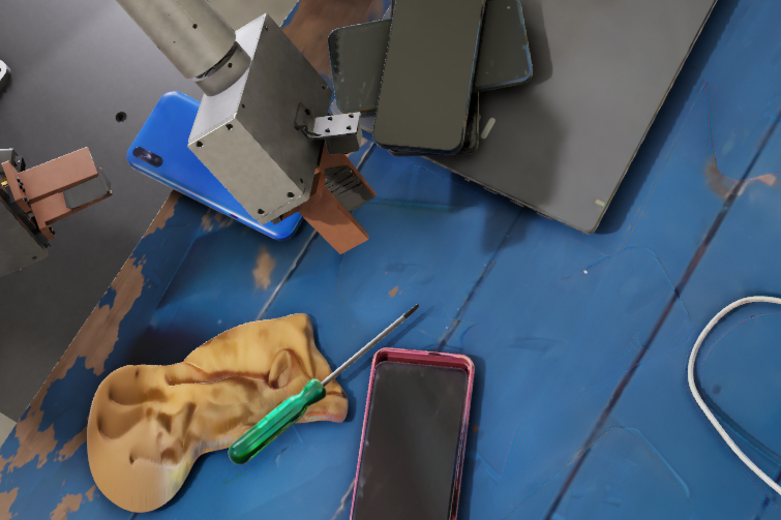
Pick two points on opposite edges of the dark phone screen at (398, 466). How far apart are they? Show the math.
Actual size ≈ 7.6 cm
Edge pixels: (360, 461), (456, 474)
Size in pixels = sqrt((456 - 360)^2 + (474 - 461)^2) = 97 px
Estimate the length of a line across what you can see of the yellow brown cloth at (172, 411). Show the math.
Actual size ≈ 20.3 cm
Edge pixels: (92, 474), (298, 313)
Size in pixels = sqrt((298 - 92)^2 + (474 - 313)^2) = 261 px
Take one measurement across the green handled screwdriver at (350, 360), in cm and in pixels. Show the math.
Actual size ≈ 18.9 cm
Edge pixels: (230, 460), (418, 305)
Size in pixels = sqrt((418 - 230)^2 + (460 - 305)^2) = 244 px
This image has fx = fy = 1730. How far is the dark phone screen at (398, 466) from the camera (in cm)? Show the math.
Depth = focal length * actual size / size in pixels = 1730 * 7.6 / 97 = 135.5 cm
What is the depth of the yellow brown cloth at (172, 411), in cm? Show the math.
Depth = focal length * actual size / size in pixels = 1730 * 20.3 / 261 = 134.6 cm
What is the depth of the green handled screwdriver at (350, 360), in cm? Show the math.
Depth = focal length * actual size / size in pixels = 1730 * 18.9 / 244 = 134.0 cm
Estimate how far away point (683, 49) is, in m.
1.427
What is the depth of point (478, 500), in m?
1.332
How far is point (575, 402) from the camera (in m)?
1.352
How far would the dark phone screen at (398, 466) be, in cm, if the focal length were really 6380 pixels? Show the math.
Depth = focal length * actual size / size in pixels = 6380 * 7.6 / 97 = 499.9 cm
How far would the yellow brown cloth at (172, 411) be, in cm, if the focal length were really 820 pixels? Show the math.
Depth = focal length * actual size / size in pixels = 820 * 20.3 / 261 = 63.8 cm
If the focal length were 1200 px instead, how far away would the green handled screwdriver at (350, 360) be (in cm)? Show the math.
Depth = focal length * actual size / size in pixels = 1200 * 18.9 / 244 = 93.0 cm
